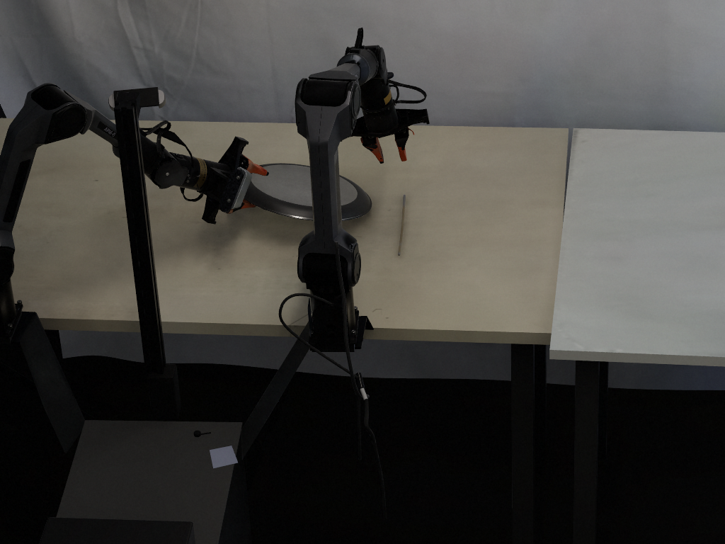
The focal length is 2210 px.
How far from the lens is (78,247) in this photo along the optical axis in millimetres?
4046

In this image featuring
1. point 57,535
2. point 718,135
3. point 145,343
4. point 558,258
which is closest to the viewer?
point 57,535

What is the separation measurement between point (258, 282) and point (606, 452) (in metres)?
1.061

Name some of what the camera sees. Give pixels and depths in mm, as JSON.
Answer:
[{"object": "black cable", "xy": [384, 506], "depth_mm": 3716}]

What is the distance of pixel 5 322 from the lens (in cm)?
376.2

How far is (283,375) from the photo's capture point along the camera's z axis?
3724 mm

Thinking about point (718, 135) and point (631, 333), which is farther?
point (718, 135)

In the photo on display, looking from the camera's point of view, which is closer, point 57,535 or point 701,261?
point 57,535

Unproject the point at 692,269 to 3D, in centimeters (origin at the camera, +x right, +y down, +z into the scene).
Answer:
(57.8, -0.4, 387.2)

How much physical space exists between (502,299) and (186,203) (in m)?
0.677

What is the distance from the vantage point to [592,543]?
4004 mm

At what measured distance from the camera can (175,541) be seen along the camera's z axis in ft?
11.085

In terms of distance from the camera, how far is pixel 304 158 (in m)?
4.277

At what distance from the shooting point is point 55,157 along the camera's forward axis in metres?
4.321

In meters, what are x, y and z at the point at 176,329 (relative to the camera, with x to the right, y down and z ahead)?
(-0.323, 0.099, 3.842)

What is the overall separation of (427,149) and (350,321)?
0.682 metres

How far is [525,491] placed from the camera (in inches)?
160.52

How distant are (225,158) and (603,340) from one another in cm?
77.4
